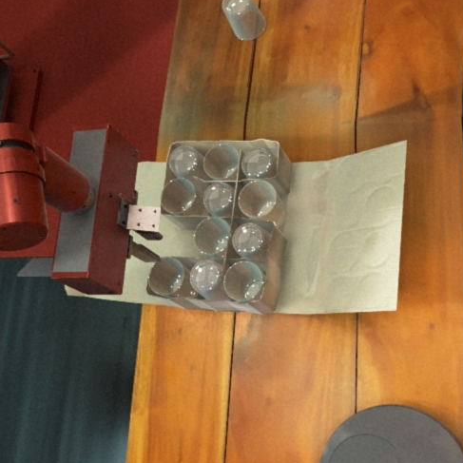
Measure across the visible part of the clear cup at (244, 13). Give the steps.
True size ≈ 4.4 cm
Edge pixels: (229, 21), (257, 7)
Size in pixels = √((257 - 229)² + (21 - 7)²) = 31 px
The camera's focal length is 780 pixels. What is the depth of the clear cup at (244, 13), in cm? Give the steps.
Distance from the camera = focal length × true size / size in pixels = 780 × 4.4 / 31 = 110.7 cm
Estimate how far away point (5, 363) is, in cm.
159.4
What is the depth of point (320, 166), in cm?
101.4
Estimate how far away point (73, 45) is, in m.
1.466
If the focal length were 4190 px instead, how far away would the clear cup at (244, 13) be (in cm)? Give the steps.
Distance from the camera = focal length × true size / size in pixels = 4190 × 4.4 / 31 = 594.7 cm
